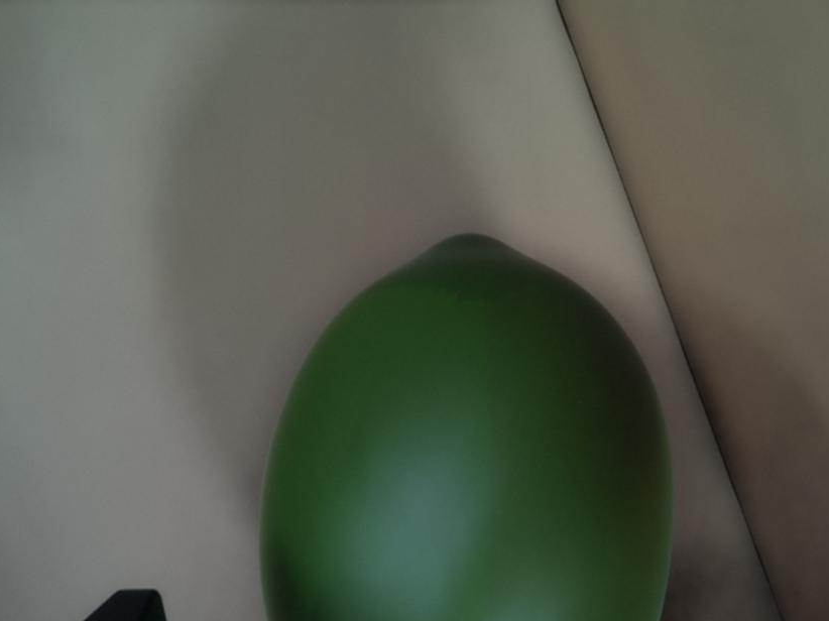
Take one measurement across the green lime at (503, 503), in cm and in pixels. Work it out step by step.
Physical size ~ 5.2 cm
Endpoints: (260, 503), (673, 503)
Size in the image = 673 - 260 = 413 px
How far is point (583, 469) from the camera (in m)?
0.098
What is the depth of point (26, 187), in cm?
14.0
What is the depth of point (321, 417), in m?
0.106
